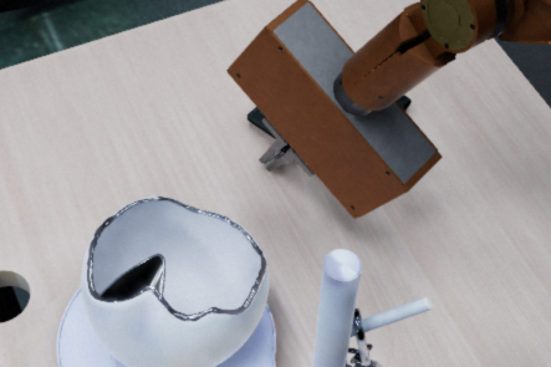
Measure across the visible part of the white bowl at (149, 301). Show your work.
Real span ≈ 13.0 cm
Edges: (83, 261), (259, 320)
Span in the image = √((259 − 83)² + (320 − 261)²) = 186 px
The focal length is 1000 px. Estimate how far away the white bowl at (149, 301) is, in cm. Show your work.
Distance from the camera = focal length × real span ÷ span in the image = 1000 × 13.0 ÷ 186 = 69.9 cm
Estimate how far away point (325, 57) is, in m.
0.716
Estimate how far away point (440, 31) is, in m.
0.605
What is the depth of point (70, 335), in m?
0.767
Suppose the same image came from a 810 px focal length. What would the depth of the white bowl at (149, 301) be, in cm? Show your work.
Distance from the camera = focal length × real span ÷ span in the image = 810 × 13.0 ÷ 186 = 56.6 cm
